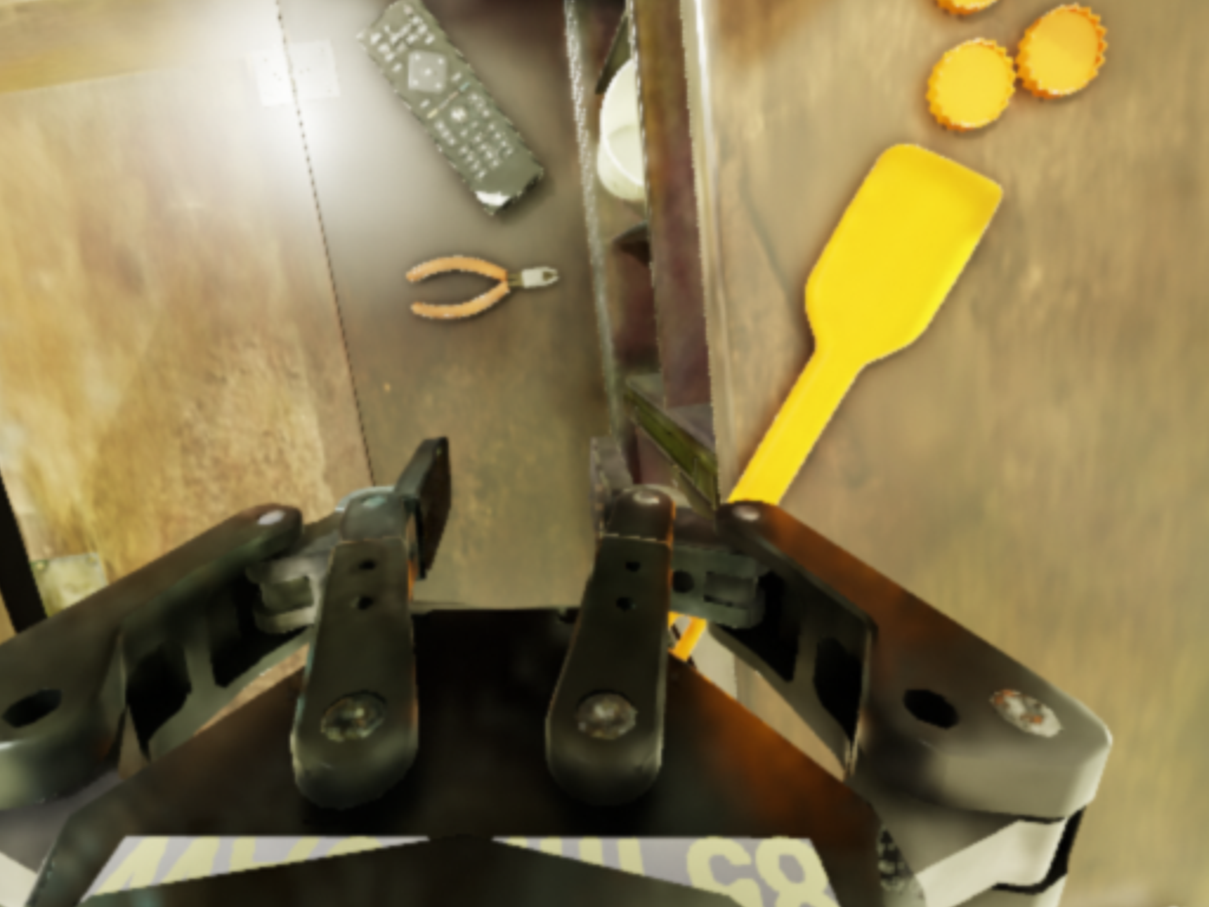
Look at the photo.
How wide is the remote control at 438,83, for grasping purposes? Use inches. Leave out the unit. 2.2
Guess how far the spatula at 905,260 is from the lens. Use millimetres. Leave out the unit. 221
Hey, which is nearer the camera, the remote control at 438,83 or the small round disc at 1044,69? small round disc
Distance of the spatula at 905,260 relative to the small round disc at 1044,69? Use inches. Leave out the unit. 3.6
